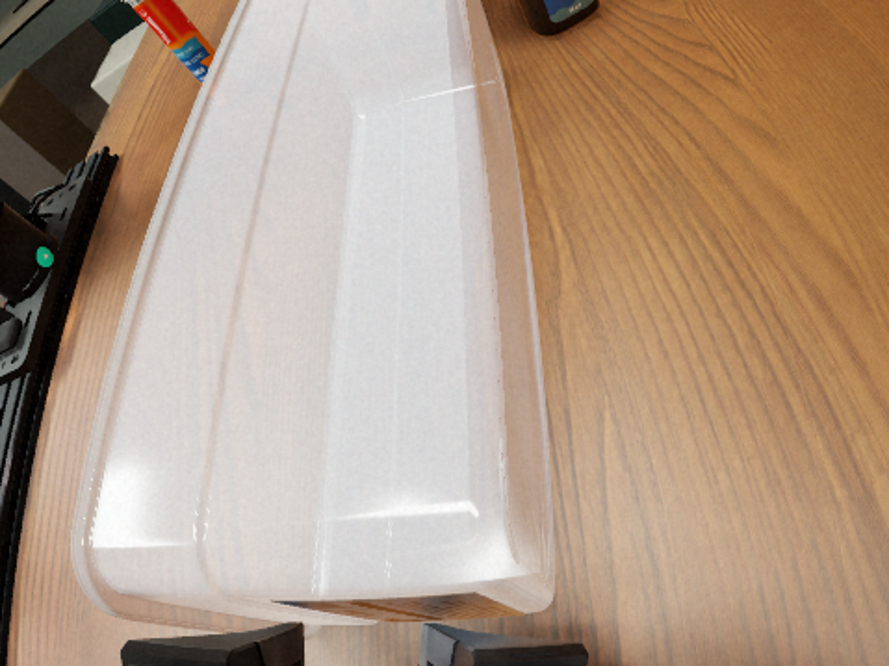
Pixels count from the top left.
How far in the gripper's pointing direction does the orange container at 186,51 lie beyond the fingertips? Answer in m.

0.252 m

What's the approach distance from the fingertips to the surface at 581,457? Answer in m.

0.051 m

To point my fingers straight at the orange container at 186,51, up or down in my image?

Up

My fingers vs the orange container at 186,51: how far apart, left to right? Answer in m.

Left by 0.146 m

